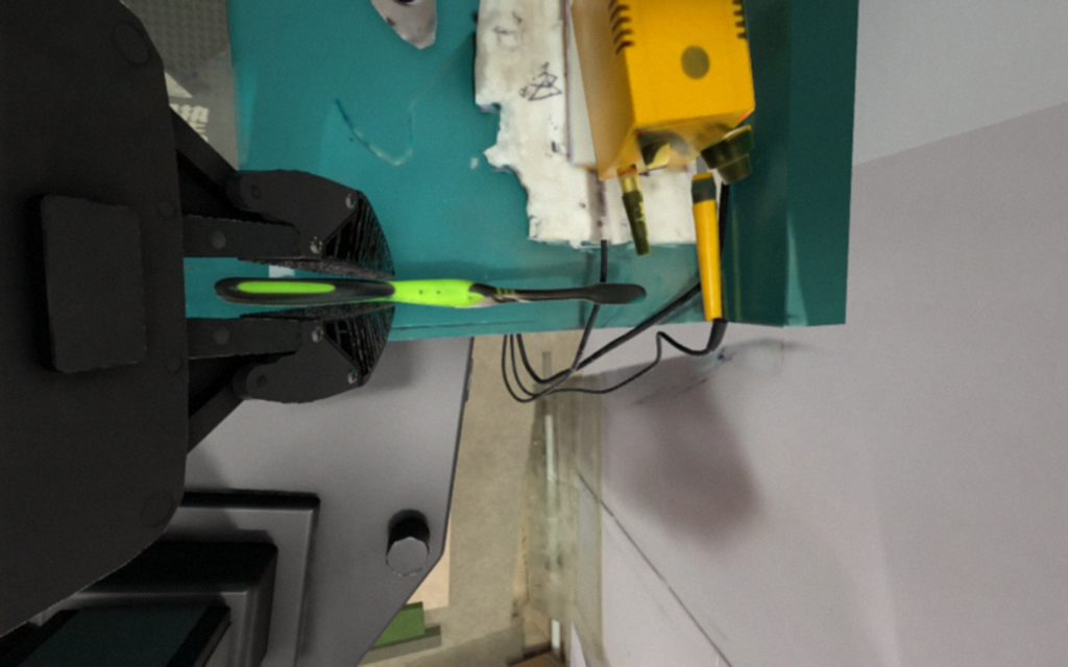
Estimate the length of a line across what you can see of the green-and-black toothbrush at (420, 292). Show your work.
Real size ≈ 18.7 cm
Edges: (215, 290), (646, 295)
Apparent size = sqrt((646 - 215)^2 + (295 - 290)^2) = 431 px
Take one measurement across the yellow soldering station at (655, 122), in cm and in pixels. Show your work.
Real size ≈ 7.0 cm
Edges: (590, 129), (748, 114)
Apparent size = sqrt((748 - 590)^2 + (129 - 114)^2) = 159 px
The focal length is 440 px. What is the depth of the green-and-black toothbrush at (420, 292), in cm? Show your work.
Distance = focal length * real size / apparent size = 440 * 18.7 / 431 = 19.1 cm
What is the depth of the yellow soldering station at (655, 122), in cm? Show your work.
Distance = focal length * real size / apparent size = 440 * 7.0 / 159 = 19.4 cm
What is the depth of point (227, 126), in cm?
19.0
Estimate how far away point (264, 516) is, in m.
0.514
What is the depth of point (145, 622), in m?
0.403
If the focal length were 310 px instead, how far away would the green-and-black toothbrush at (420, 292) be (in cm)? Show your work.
Distance = focal length * real size / apparent size = 310 * 18.7 / 431 = 13.5 cm
